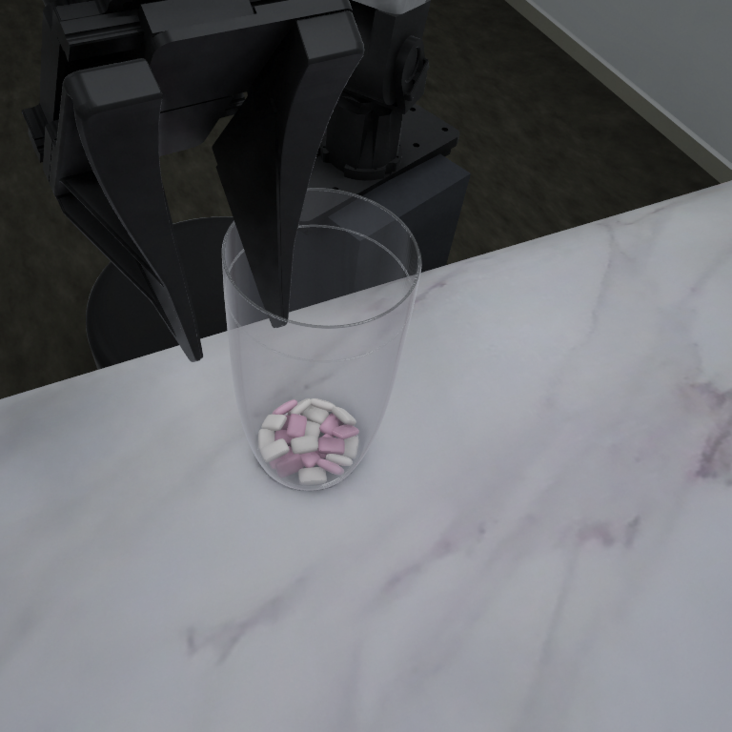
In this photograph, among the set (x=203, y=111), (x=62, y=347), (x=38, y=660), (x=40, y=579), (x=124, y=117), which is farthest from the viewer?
(x=62, y=347)

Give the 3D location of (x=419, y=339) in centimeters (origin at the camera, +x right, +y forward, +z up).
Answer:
(3.7, 47.8, 1.8)

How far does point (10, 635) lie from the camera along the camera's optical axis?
0.333m

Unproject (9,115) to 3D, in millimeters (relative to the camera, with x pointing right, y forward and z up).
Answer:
(-912, 1755, 639)

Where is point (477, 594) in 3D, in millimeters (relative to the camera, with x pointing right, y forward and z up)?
(60, 370, -123)

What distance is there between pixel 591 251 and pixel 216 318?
716 millimetres

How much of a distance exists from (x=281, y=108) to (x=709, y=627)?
346 mm

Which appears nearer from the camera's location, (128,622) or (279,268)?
(279,268)

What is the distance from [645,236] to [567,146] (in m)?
1.494

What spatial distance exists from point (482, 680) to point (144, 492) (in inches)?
8.13

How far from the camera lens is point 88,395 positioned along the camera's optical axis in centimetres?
42.3

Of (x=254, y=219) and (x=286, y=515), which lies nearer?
(x=254, y=219)

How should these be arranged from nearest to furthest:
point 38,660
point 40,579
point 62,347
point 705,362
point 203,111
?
point 203,111 → point 38,660 → point 40,579 → point 705,362 → point 62,347

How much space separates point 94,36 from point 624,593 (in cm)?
36.1

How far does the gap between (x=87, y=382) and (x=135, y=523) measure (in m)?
0.109

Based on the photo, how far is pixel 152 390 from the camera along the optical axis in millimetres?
429

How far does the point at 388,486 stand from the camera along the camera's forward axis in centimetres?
40.5

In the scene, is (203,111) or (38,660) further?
(38,660)

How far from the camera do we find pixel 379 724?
1.069 ft

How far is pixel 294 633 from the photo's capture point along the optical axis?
348 mm

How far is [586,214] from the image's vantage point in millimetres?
1754

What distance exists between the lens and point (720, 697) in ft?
1.149

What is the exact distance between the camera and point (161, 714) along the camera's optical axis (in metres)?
0.319
